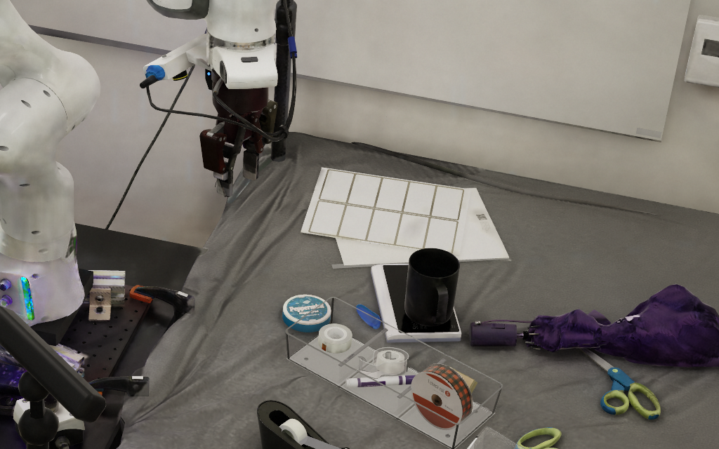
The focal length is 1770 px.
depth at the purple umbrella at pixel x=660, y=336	9.3 feet
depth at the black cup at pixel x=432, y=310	9.3 feet
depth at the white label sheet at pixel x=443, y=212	10.4 feet
